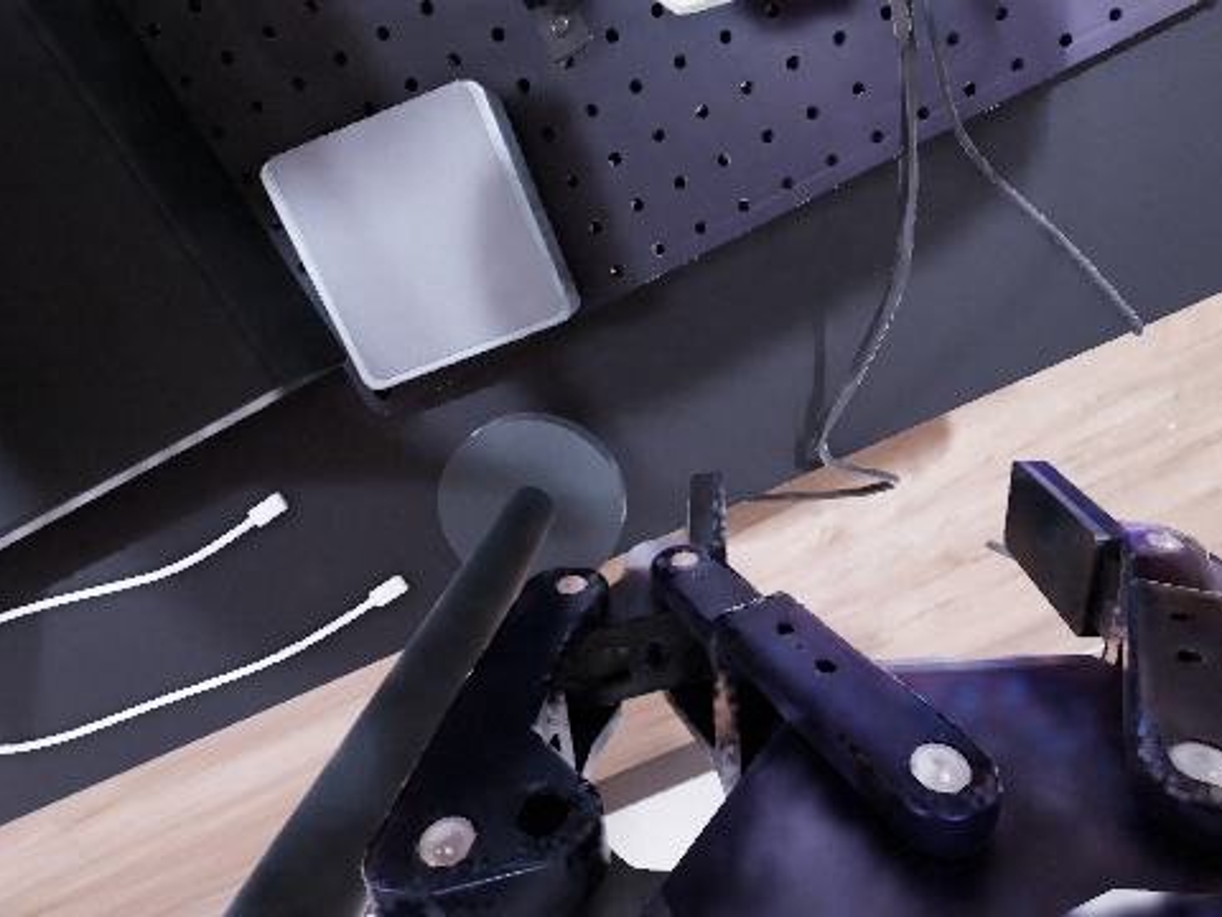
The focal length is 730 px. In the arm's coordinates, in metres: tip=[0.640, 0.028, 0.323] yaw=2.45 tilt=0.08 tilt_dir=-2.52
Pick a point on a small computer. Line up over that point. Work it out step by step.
Small computer: pixel (451, 258)
Going straight down, the gripper lands at: (757, 337)
Gap right in the picture ≈ -0.154 m
Gap up in the picture ≈ 0.054 m
Picture right, in the arm's axes = (cos(yaw), sin(yaw)) = (cos(2.45), sin(2.45)) = (-0.770, 0.638)
Picture up, in the arm's axes = (-sin(yaw), cos(yaw)) = (-0.638, -0.770)
Move = gap right · picture right + gap up · picture up = -0.154 · (-0.770, 0.638) + 0.054 · (-0.638, -0.770) = (0.084, -0.140) m
Goal = tip + move = (0.640, 0.028) + (0.084, -0.140) = (0.724, -0.112) m
Length of the move = √(0.084² + (-0.140)²) = 0.163 m
Already lined up (within 0.02 m)? 0.163 ≥ 0.02, so no
